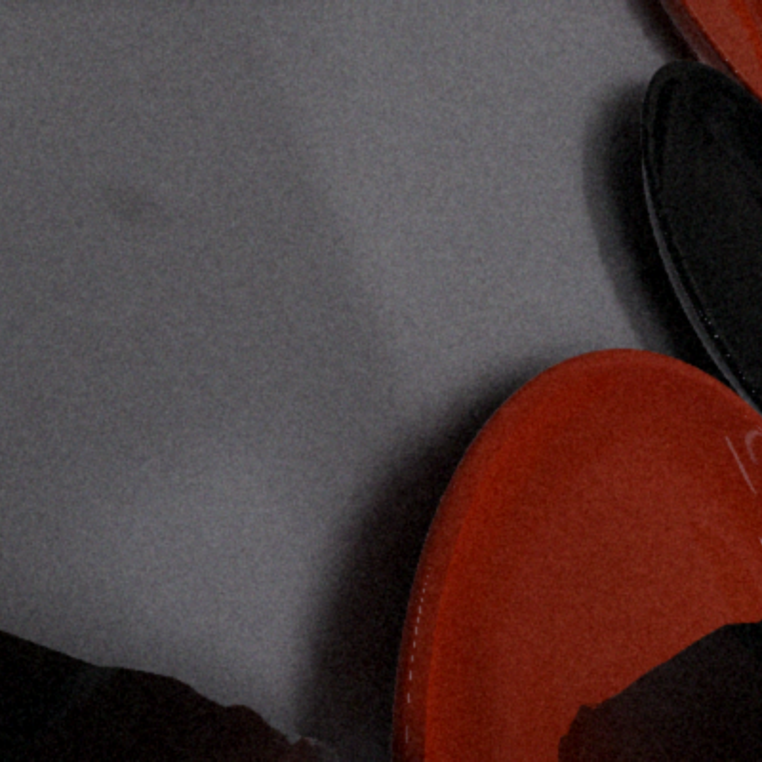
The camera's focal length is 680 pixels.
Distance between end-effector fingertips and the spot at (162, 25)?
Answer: It measures 11.9 cm.
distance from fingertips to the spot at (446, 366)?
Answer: Approximately 6.7 cm.
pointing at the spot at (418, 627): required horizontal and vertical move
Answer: Slide 0.5 cm left and 0.4 cm up.
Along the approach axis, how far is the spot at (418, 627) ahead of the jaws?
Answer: Estimated 1.1 cm.
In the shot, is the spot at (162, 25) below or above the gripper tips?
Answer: In the shot, the spot at (162, 25) is above the gripper tips.
